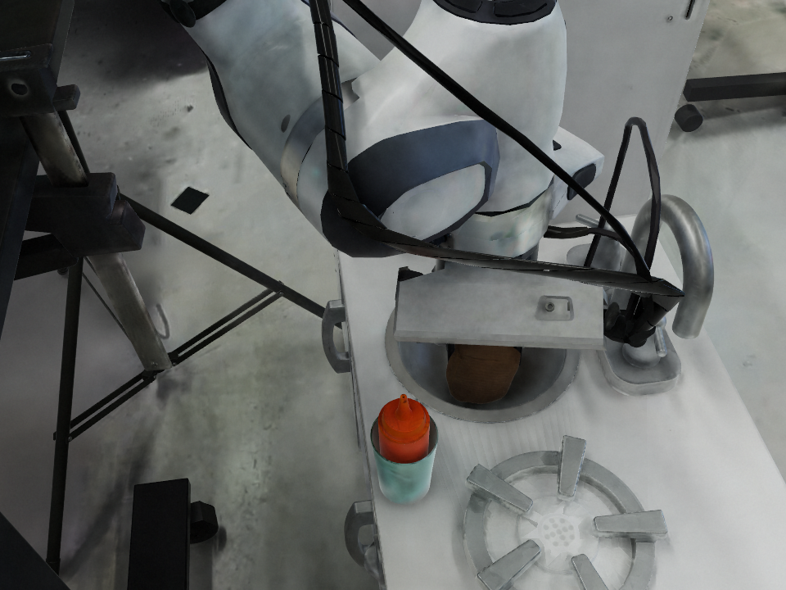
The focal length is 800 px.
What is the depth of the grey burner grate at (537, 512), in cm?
54.8
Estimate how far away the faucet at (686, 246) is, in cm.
56.8
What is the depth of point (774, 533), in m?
0.564
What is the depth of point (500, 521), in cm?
57.6
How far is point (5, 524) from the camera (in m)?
0.495
